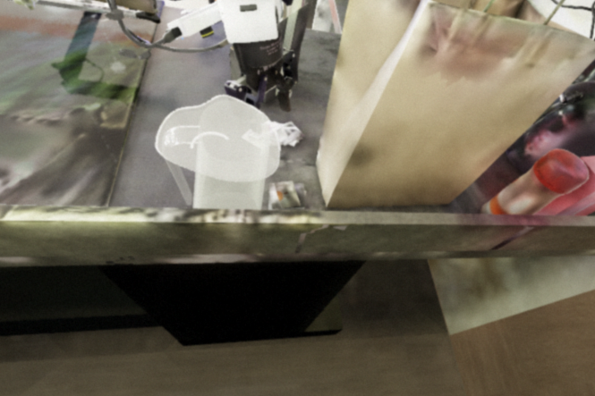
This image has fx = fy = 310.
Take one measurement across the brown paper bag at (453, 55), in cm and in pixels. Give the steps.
Actual span ≈ 30.3 cm
Edge pixels: (341, 32), (575, 80)
Apparent span = √((575 − 341)² + (80 − 32)²) = 239 px
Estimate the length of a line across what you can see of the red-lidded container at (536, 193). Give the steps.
Actual span ≈ 6.4 cm
Edge pixels: (523, 175), (545, 206)
Apparent span = √((545 − 523)² + (206 − 175)²) = 38 px
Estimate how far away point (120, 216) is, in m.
0.367
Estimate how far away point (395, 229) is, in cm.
45.9
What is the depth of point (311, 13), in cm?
150.3
